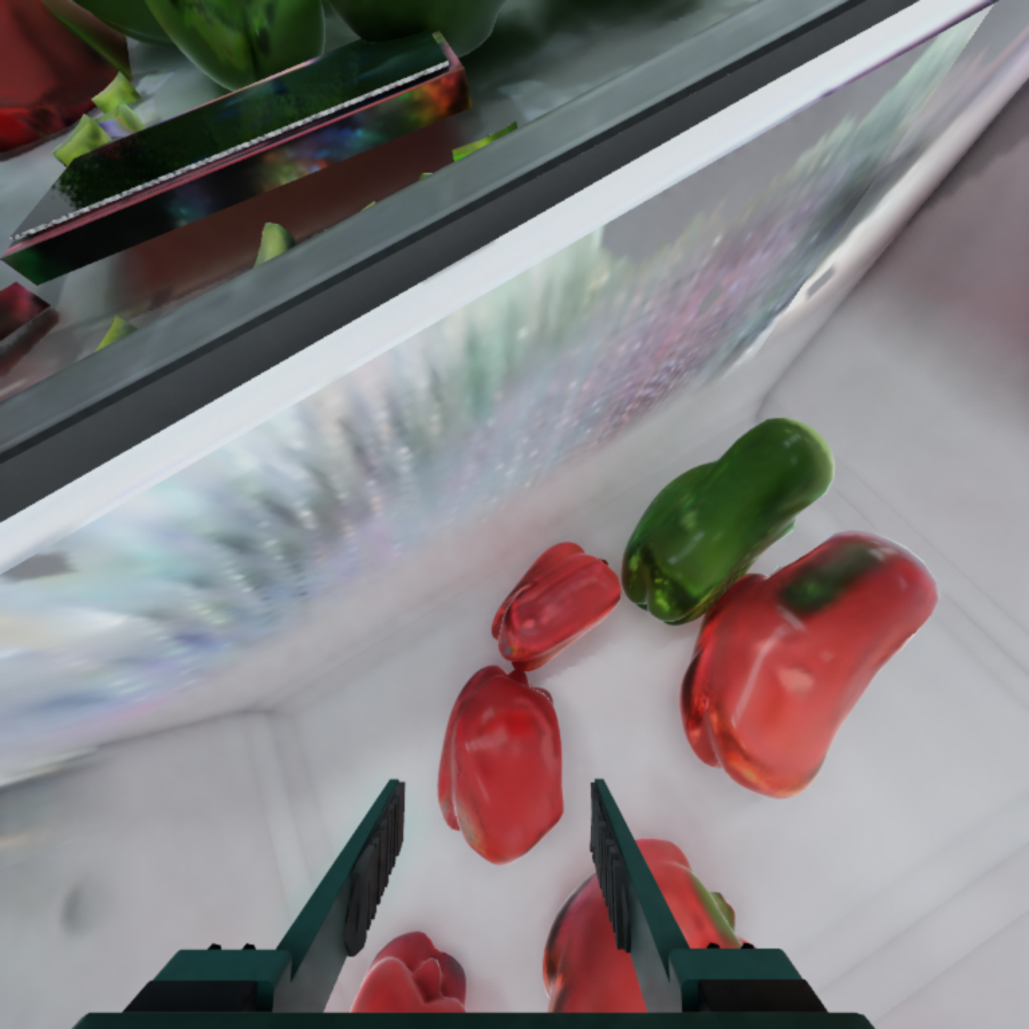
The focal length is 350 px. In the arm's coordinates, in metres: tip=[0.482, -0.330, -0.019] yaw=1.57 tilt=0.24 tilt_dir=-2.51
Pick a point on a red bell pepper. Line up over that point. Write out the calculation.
Red bell pepper: at (499, 781)
Spot straight below the gripper: (509, 778)
Error right in the picture ≈ -0.005 m
Error up in the picture ≈ -0.001 m
Picture right, in the arm's axes = (cos(yaw), sin(yaw)) = (cos(1.57), sin(1.57)) = (0.001, 1.000)
Picture up, in the arm's axes = (-sin(yaw), cos(yaw)) = (-1.000, 0.001)
Move = error right × picture right + error up × picture up = -0.005 × (0.001, 1.000) + (-0.001) × (-1.000, 0.001) = (0.001, -0.005) m
Goal = tip + move = (0.482, -0.330) + (0.001, -0.005) = (0.483, -0.335) m
Distance to move = √(0.001² + (-0.005)²) = 0.005 m
Lined up before moving (within 0.02 m)? 0.005 < 0.02, so yes
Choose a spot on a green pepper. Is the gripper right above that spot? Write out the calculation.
Green pepper: at (688, 544)
Spot straight below the gripper: (509, 778)
Error right in the picture ≈ 0.108 m
Error up in the picture ≈ 0.124 m
Picture right, in the arm's axes = (cos(yaw), sin(yaw)) = (cos(1.57), sin(1.57)) = (0.001, 1.000)
Picture up, in the arm's axes = (-sin(yaw), cos(yaw)) = (-1.000, 0.001)
Move = error right × picture right + error up × picture up = 0.108 × (0.001, 1.000) + 0.124 × (-1.000, 0.001) = (-0.124, 0.108) m
Goal = tip + move = (0.482, -0.330) + (-0.124, 0.108) = (0.358, -0.222) m
Distance to move = √((-0.124)² + 0.108²) = 0.164 m
Lined up (within 0.02 m)? 0.164 ≥ 0.02, so no
